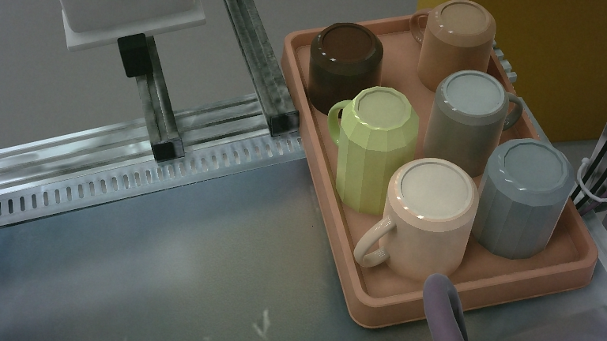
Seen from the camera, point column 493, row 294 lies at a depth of 0.673 m.
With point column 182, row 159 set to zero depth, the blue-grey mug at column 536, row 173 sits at -0.161 m.
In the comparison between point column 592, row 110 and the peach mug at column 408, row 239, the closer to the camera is the peach mug at column 408, row 239.
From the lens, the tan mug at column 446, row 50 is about 0.771 m away.
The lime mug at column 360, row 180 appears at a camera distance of 0.688 m.
